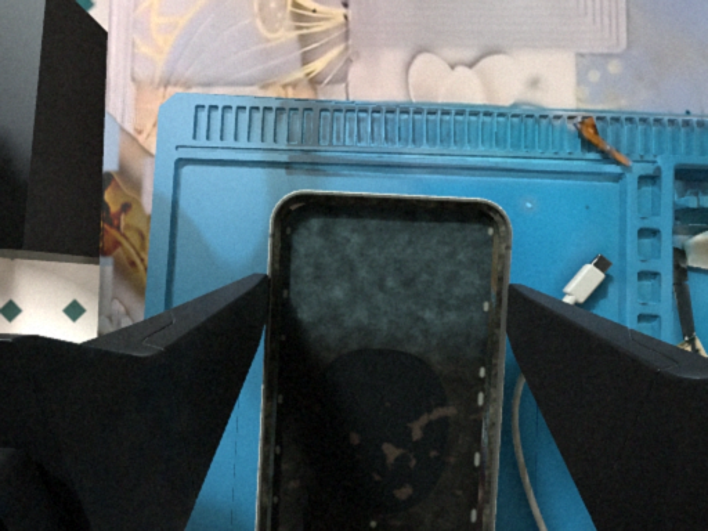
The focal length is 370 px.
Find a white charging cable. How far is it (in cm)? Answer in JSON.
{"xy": [585, 281], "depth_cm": 15.7}
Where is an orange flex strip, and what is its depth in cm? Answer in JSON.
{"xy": [585, 129], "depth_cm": 16.2}
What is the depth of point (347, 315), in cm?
11.4
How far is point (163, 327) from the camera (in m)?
0.068
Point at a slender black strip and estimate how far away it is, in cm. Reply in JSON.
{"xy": [678, 275], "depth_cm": 16.2}
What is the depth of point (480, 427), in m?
0.114
